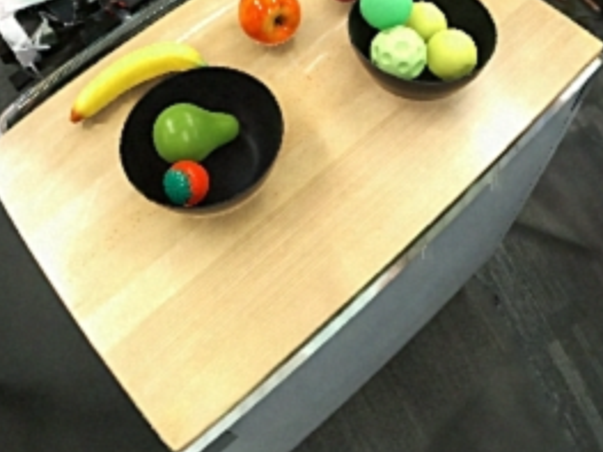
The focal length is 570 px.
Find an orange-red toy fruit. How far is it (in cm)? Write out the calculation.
Position in the image: (280, 8)
Opposite edges: (239, 13), (302, 13)
Size in the image = 302 − 239 = 63 px
Physical size ≈ 7.5 cm
Depth = focal length × physical size ÷ size in the image = 570 × 7.5 ÷ 63 = 67.9 cm
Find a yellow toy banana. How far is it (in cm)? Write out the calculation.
Position in the image: (138, 72)
Opposite edges: (75, 99), (194, 48)
Size in the image = √((194 − 75)² + (99 − 48)²) = 129 px
Physical size ≈ 15.7 cm
Depth = focal length × physical size ÷ size in the image = 570 × 15.7 ÷ 129 = 69.4 cm
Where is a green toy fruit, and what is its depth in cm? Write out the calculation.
Position in the image: (186, 120)
Opposite edges: (153, 126), (220, 144)
Size in the image = √((220 − 153)² + (144 − 126)²) = 69 px
Physical size ≈ 7.4 cm
Depth = focal length × physical size ÷ size in the image = 570 × 7.4 ÷ 69 = 61.1 cm
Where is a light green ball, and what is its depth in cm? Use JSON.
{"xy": [377, 1], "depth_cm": 60.5}
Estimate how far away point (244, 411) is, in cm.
50.9
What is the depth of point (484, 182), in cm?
61.0
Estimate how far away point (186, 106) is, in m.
0.578
